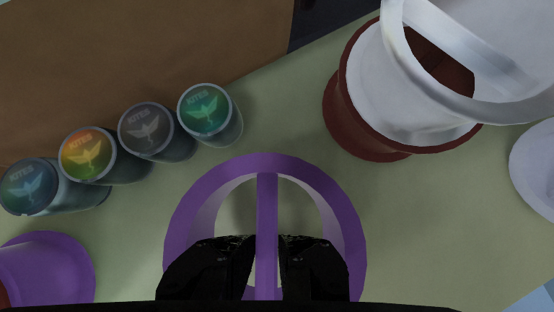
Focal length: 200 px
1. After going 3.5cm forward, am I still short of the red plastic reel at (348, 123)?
Yes.
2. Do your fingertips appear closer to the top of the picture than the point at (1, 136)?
No.
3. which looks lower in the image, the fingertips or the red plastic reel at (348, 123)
The fingertips.
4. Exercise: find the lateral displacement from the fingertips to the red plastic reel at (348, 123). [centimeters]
8.8 right
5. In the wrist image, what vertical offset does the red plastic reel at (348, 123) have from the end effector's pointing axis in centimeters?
11.0 up
